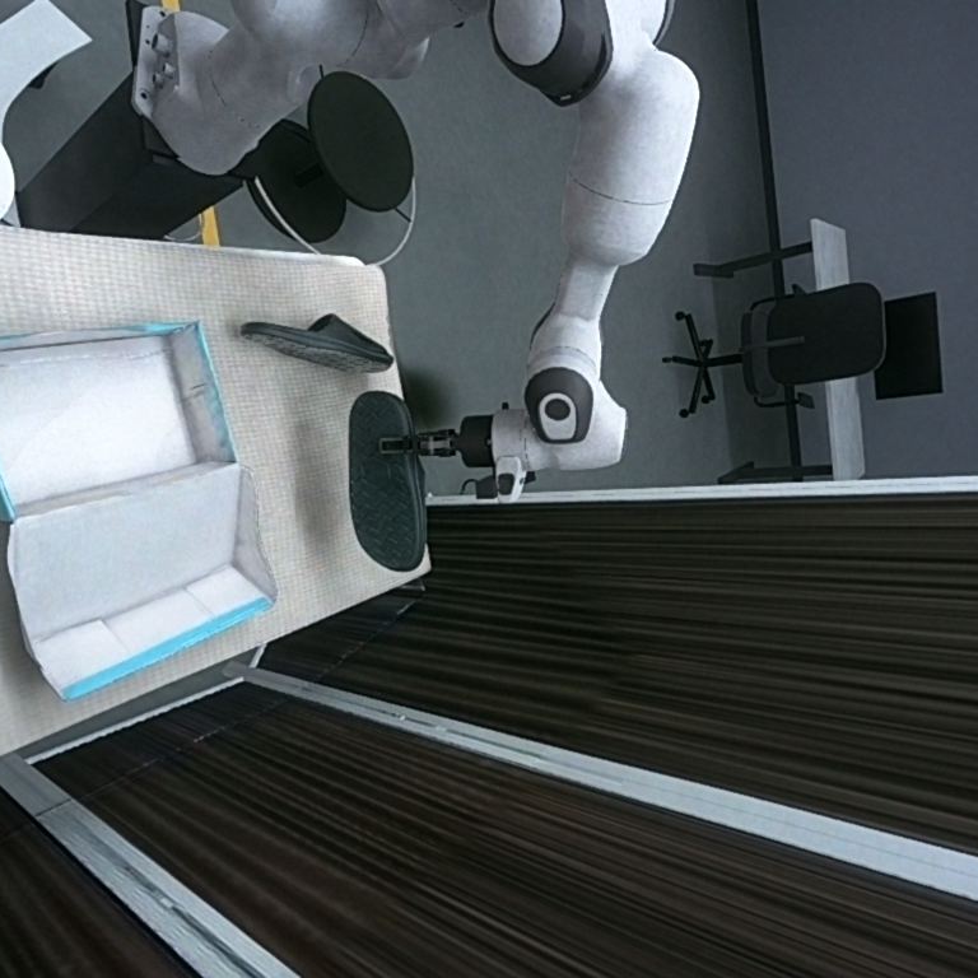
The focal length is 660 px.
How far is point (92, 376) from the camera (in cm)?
86.3
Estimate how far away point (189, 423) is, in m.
0.950
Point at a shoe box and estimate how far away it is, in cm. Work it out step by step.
Position in the image: (111, 535)
Opposite edges: (57, 331), (173, 653)
Span in the image = sqrt((173 - 57)^2 + (653 - 331)^2) = 342 px
Physical span: about 43.0 cm
Distance = focal length * physical span / span in the image = 660 * 43.0 / 342 = 83.0 cm
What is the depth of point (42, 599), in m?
0.782
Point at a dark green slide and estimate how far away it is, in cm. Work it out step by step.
Position in the image: (394, 516)
Opposite edges: (387, 392), (387, 569)
Span in the image = 569 - 392 = 177 px
Physical span: about 26.5 cm
Distance = focal length * physical span / span in the image = 660 * 26.5 / 177 = 98.8 cm
